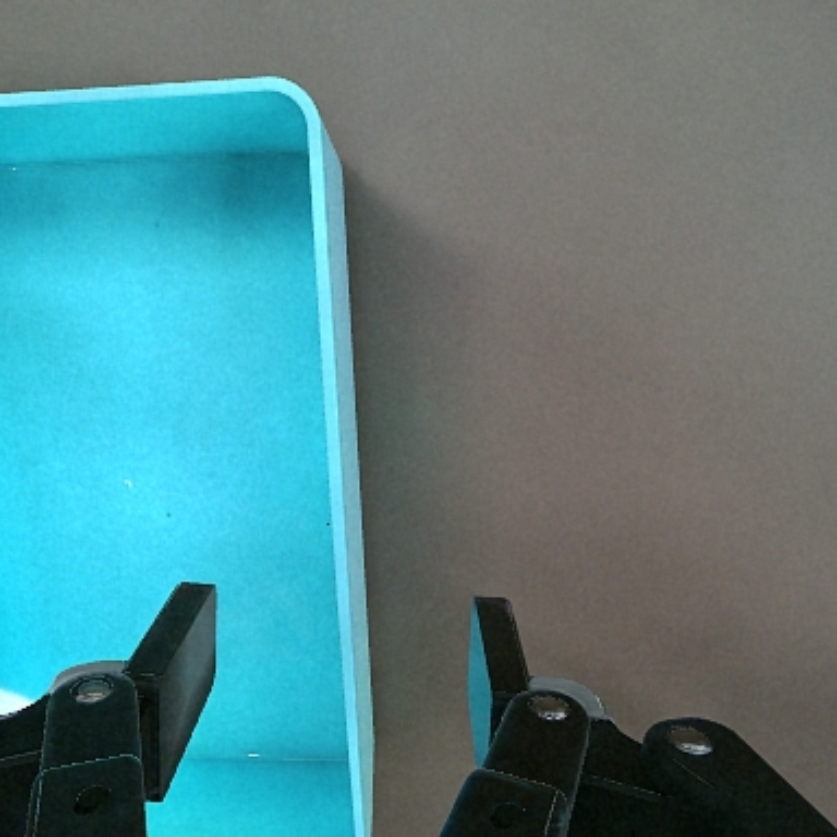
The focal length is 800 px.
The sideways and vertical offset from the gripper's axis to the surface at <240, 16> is 5.7 cm left and 17.2 cm up.
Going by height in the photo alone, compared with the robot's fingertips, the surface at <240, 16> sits higher.
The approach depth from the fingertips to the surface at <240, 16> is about 21.0 cm.
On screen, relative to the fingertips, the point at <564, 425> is higher.
